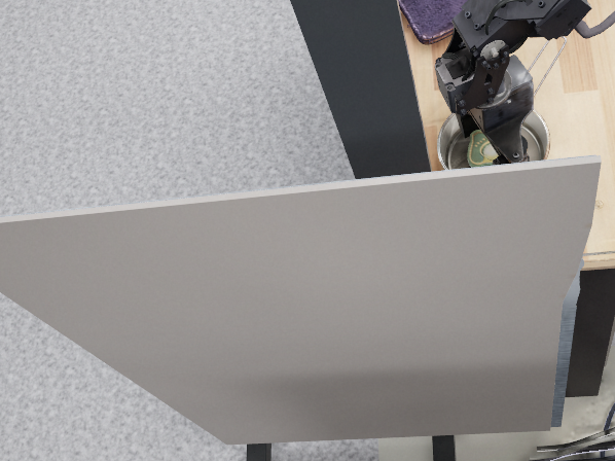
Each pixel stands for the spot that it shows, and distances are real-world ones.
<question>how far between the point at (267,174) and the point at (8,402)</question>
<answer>About 1.8 ft</answer>
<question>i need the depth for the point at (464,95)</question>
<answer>About 2.1 ft</answer>
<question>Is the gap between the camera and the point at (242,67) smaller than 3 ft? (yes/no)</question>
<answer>No</answer>
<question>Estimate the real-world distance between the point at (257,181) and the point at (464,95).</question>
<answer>About 2.7 ft</answer>
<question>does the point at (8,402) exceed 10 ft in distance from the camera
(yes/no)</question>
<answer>No</answer>
